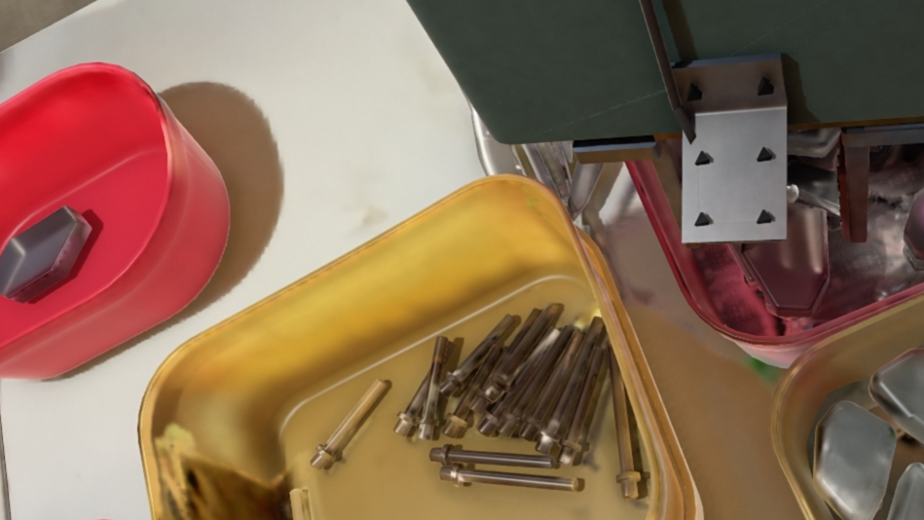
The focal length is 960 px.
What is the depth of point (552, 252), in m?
0.401
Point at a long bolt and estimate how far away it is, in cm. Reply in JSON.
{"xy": [453, 418], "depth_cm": 40.3}
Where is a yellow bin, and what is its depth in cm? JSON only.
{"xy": [847, 364], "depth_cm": 36.2}
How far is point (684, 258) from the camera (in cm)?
38.4
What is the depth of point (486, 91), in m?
0.259
